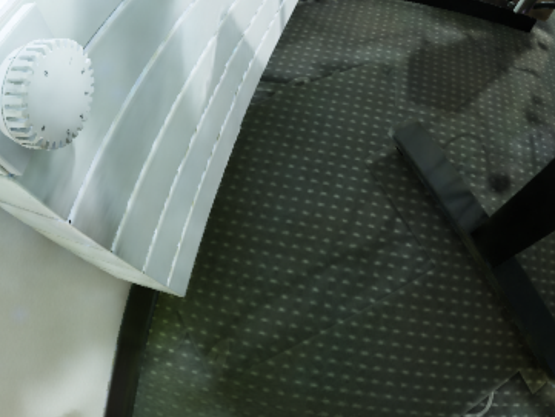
How much farther off is the surface at (369, 388) than the surface at (100, 319) in mm? Digits only.
Answer:
83
Tell me how far into the scene the surface at (216, 240) sits, measured from the camera. (in mm) Digits only.
Answer:
724
between the surface at (294, 160) and the surface at (525, 285) which is further from camera
Answer:
surface at (294, 160)
Distance, the surface at (100, 319) to the surface at (474, 266) in mm? Digits only.
Answer:
688
Report the depth value at the surface at (474, 266). (in mm) Digits only.
Answer:
659
1000 millimetres: is the surface at (520, 346) farther than that from the camera?
Answer:
no
